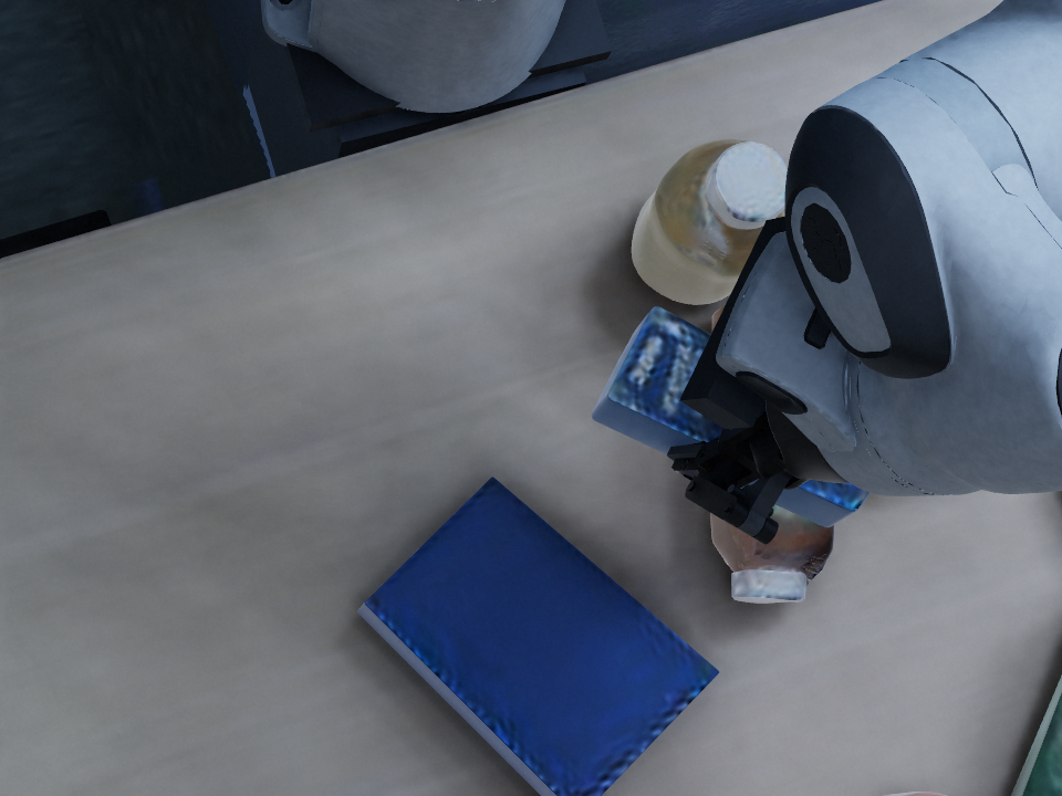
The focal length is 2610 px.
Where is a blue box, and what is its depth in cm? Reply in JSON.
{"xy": [534, 699], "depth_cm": 132.7}
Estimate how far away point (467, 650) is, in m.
1.324
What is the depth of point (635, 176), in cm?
143.7
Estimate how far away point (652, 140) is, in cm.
144.3
